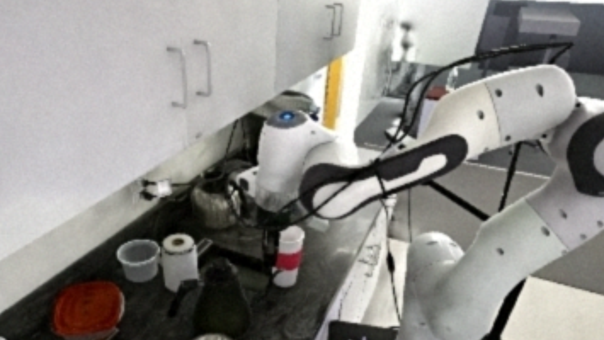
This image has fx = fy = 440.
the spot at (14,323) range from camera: 0.89 m
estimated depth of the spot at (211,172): 1.46 m
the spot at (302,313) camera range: 1.11 m
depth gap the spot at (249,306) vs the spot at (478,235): 0.26 m
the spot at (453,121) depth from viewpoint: 0.69 m
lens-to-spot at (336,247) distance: 1.40 m
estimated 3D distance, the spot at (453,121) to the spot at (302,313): 0.65 m
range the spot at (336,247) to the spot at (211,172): 0.48 m
